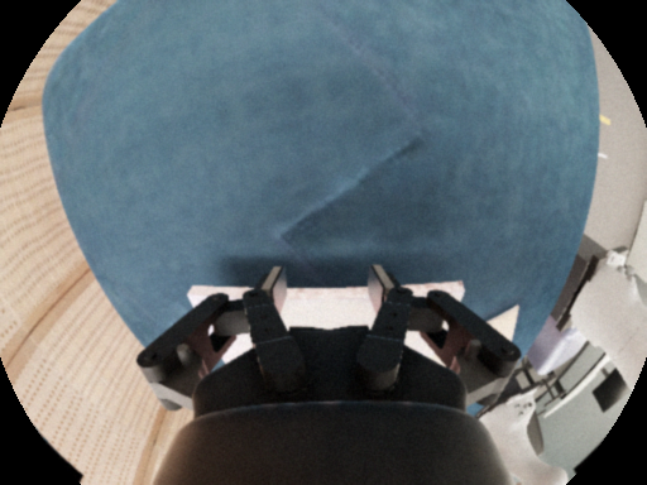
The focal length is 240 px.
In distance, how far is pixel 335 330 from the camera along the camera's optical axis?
0.282 feet

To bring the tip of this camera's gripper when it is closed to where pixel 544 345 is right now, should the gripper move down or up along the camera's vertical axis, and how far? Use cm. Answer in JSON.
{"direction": "down", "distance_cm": 25.5}

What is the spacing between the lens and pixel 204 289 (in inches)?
6.36

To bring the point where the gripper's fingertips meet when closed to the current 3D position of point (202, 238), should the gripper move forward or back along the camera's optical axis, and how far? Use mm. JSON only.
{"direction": "forward", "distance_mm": 38}

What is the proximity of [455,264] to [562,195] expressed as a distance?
168mm

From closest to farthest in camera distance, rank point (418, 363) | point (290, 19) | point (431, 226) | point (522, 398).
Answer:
point (418, 363)
point (290, 19)
point (431, 226)
point (522, 398)

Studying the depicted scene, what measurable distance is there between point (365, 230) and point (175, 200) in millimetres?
165

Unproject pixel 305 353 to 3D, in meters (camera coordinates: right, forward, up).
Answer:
(-0.006, 0.072, -0.036)

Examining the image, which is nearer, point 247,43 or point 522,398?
point 247,43

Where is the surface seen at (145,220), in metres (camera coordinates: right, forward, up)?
(-0.171, 0.182, 0.021)

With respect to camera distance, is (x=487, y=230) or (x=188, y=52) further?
(x=487, y=230)

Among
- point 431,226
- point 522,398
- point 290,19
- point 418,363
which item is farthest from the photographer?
point 522,398

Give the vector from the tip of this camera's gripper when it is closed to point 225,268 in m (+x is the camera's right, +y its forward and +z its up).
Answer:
(-0.094, 0.053, 0.001)

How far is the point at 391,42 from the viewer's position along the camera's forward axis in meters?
0.119

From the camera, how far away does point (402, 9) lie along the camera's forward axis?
104 millimetres

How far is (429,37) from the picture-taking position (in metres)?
0.114

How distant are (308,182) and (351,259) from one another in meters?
0.076

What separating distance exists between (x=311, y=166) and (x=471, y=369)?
0.508 ft

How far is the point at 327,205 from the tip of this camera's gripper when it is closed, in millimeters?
59

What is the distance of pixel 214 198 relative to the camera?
6.89 inches

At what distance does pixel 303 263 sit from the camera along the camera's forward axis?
0.669ft

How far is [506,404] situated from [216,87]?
901 millimetres

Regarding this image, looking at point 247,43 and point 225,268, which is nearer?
point 247,43

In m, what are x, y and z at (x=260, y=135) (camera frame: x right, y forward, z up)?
(-0.045, 0.153, 0.076)

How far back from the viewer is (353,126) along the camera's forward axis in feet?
0.496

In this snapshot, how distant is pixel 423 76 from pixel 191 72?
17.2cm

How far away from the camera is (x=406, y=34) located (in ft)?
0.378
